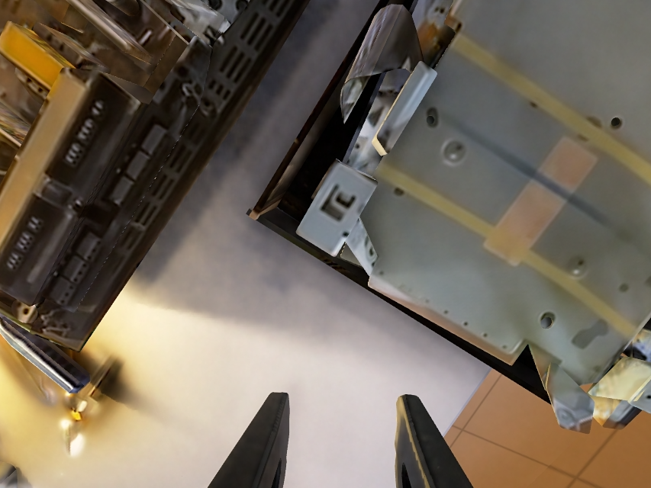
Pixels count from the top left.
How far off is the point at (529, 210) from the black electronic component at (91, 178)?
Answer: 17.1 cm
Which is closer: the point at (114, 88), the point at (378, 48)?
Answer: the point at (378, 48)
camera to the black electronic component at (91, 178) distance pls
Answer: 13.5 cm
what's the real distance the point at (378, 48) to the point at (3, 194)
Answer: 15.0 cm
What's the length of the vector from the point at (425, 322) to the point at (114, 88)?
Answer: 15.6 cm
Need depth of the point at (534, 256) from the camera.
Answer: 13.8 cm
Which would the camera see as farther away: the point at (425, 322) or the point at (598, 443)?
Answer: the point at (598, 443)
